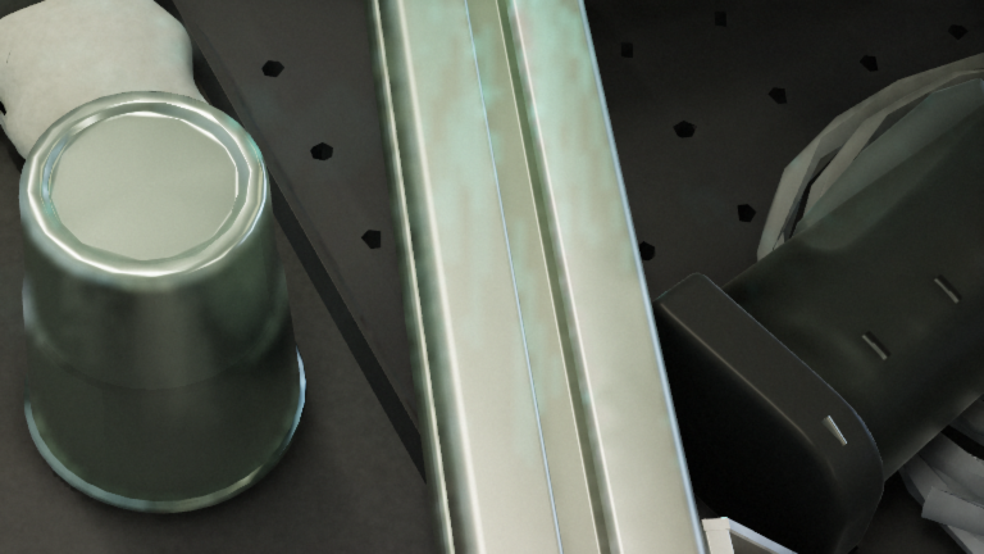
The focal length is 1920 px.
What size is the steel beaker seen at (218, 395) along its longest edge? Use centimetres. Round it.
About 8 cm.
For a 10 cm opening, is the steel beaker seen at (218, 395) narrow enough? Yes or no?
Yes.
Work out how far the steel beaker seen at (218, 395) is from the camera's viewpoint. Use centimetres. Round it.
About 35 cm.
